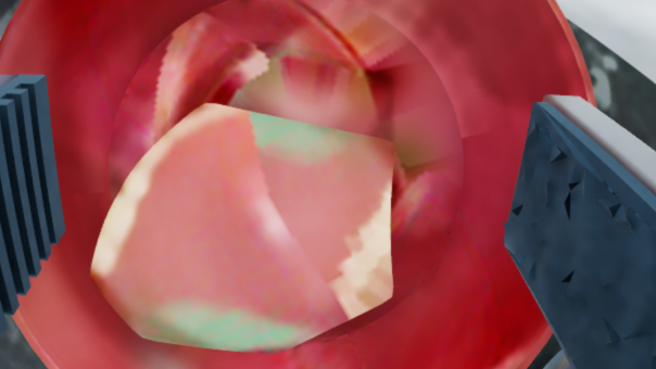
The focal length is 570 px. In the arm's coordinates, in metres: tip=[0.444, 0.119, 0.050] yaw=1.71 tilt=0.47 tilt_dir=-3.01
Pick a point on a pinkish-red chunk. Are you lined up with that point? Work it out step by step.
Pinkish-red chunk: at (210, 256)
Spot straight below the gripper: (281, 172)
Gap right in the picture ≈ -0.012 m
Gap up in the picture ≈ -0.014 m
Picture right, in the arm's axes = (cos(yaw), sin(yaw)) = (cos(1.71), sin(1.71)) = (-0.139, 0.990)
Picture up, in the arm's axes = (-sin(yaw), cos(yaw)) = (-0.990, -0.139)
Move = gap right * picture right + gap up * picture up = -0.012 * (-0.139, 0.990) + (-0.014) * (-0.990, -0.139) = (0.016, -0.010) m
Goal = tip + move = (0.444, 0.119) + (0.016, -0.010) = (0.460, 0.109) m
Distance to move = sqrt(0.016^2 + (-0.010)^2) = 0.019 m
Lined up (within 0.02 m)? 0.019 < 0.02, so yes
